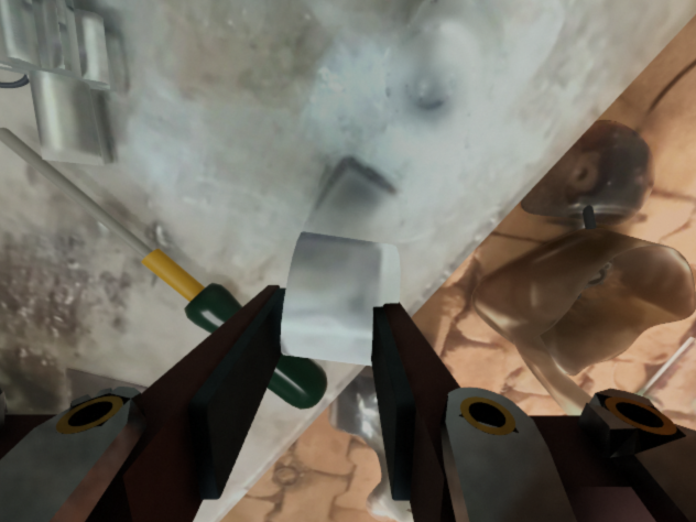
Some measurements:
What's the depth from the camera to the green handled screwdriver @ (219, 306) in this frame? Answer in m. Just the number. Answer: 0.147
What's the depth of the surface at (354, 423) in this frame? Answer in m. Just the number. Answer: 0.454
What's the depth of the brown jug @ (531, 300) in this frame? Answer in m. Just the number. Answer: 0.428
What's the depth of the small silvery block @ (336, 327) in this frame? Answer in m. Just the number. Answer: 0.082
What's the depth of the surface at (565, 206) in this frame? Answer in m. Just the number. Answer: 0.458
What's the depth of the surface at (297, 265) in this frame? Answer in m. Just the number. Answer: 0.083
